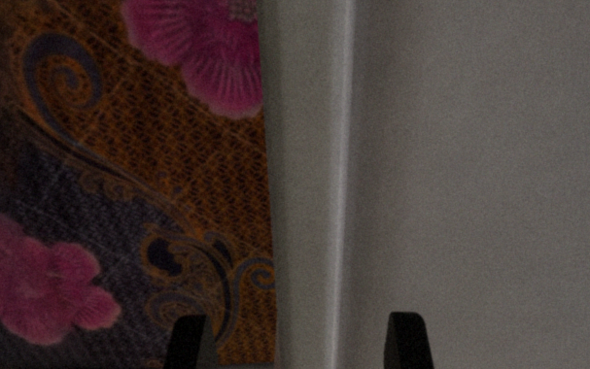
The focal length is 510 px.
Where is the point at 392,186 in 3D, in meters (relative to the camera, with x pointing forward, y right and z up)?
(0.132, 0.026, -0.001)

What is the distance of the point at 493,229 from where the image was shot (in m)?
0.141

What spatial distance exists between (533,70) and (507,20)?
0.014 metres

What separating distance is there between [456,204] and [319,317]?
0.171 ft

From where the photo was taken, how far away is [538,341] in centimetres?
17.3

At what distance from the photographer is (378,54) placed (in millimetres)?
109

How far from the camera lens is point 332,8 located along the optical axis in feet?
0.307

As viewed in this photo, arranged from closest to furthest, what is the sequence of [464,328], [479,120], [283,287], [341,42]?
1. [341,42]
2. [479,120]
3. [283,287]
4. [464,328]

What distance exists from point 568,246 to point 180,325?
0.363 ft

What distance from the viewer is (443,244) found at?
14.5cm

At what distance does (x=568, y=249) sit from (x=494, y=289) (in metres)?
0.025

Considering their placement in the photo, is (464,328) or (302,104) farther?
(464,328)

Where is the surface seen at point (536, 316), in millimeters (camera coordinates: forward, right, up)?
(165, 79, -43)

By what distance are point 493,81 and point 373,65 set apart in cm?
2.8

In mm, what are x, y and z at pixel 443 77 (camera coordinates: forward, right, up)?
(112, 34, 24)

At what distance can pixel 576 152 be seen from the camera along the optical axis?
0.407ft

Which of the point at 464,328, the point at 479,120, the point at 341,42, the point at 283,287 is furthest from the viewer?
the point at 464,328

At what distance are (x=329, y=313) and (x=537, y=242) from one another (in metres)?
0.064

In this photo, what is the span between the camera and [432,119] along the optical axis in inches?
4.70

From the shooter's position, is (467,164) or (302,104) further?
(467,164)

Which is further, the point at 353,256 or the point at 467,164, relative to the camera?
the point at 353,256

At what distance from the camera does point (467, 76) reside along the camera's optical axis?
0.112m

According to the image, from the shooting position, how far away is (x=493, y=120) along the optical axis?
119mm
